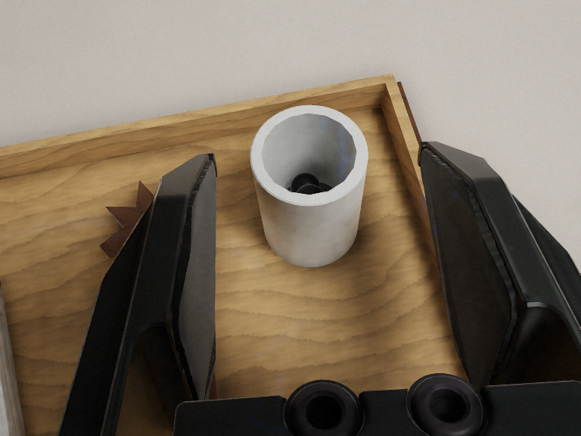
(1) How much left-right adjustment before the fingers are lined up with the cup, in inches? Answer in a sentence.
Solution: It's 0.2 inches right.
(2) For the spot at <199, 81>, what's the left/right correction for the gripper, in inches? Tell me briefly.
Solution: Just about 1.2 inches left.
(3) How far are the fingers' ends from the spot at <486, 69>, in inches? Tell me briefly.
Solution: Around 3.1 inches to the spot at <486, 69>.
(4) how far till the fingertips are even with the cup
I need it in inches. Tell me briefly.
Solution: 0.3 inches along the approach axis.
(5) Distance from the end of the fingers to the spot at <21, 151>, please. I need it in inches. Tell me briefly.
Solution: Approximately 3.1 inches.
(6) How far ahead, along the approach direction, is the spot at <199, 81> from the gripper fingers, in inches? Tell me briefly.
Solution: 2.3 inches or so.
